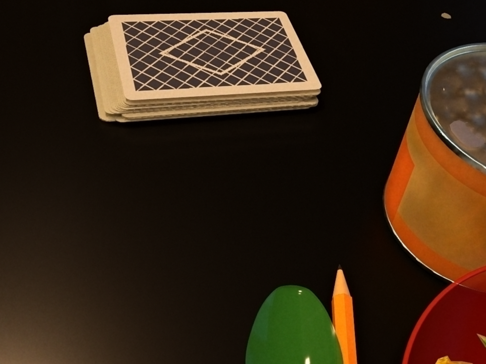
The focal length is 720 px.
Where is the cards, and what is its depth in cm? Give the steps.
Location: (212, 38)
Edge pixels: (116, 58), (302, 47)
Span in pixels = sqrt((302 - 116)^2 + (58 - 47)^2) = 186 px
Physical span: about 9.2 cm
Depth = focal length * physical span / span in pixels = 720 * 9.2 / 186 = 35.6 cm
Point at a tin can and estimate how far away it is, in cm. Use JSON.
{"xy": [438, 197], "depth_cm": 26.5}
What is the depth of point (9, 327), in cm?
24.2
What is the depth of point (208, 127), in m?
0.33
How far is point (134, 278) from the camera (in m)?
0.26
